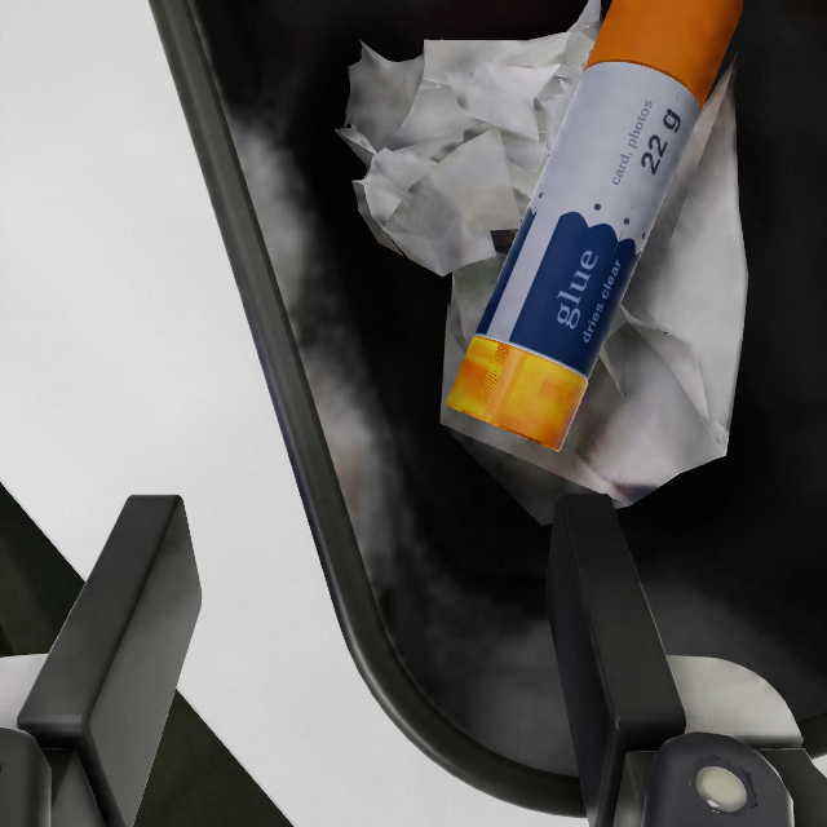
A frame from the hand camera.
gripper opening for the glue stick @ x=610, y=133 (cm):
2.6
